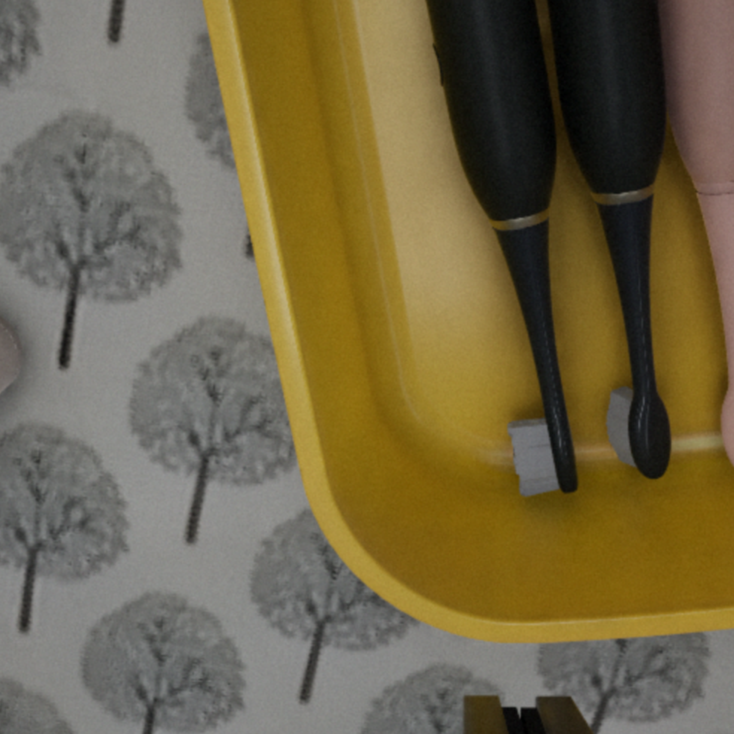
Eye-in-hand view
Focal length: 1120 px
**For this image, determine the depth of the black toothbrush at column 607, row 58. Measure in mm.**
243 mm

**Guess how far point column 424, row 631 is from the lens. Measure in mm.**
330 mm

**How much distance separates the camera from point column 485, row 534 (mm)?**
281 mm

